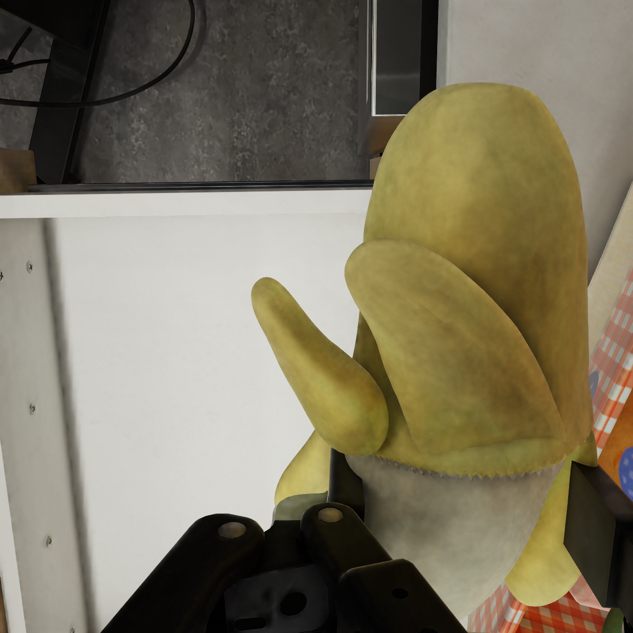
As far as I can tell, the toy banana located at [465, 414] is 4.7 inches from the camera.
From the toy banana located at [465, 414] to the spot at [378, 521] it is 1.4 inches.
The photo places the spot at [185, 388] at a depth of 19.0 inches.
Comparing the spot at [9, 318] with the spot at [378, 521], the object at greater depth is the spot at [9, 318].
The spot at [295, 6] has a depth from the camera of 42.5 inches.
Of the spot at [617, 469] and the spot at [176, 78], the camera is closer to the spot at [617, 469].
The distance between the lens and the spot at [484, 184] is 4.7 inches.
